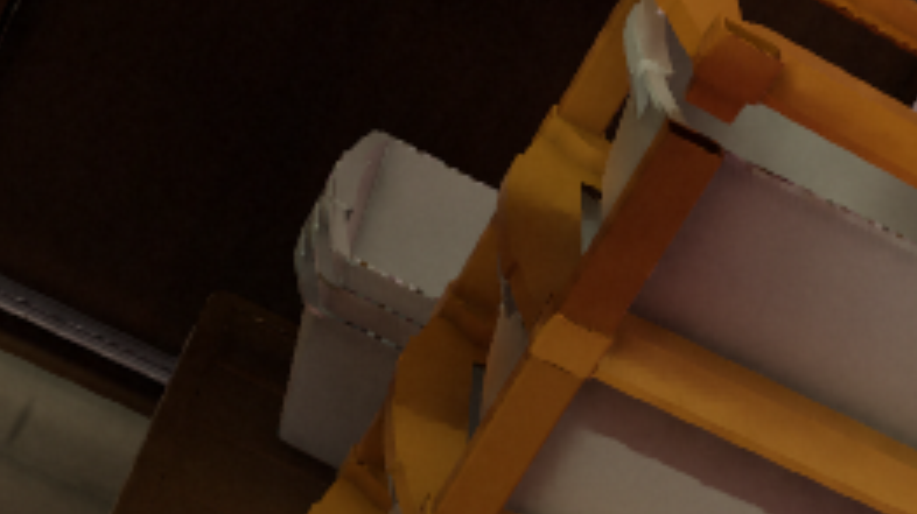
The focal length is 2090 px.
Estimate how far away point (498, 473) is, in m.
1.128
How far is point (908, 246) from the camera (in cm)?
110.2
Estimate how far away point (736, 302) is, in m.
1.130
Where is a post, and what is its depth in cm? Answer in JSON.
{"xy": [638, 208], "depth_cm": 105.7}
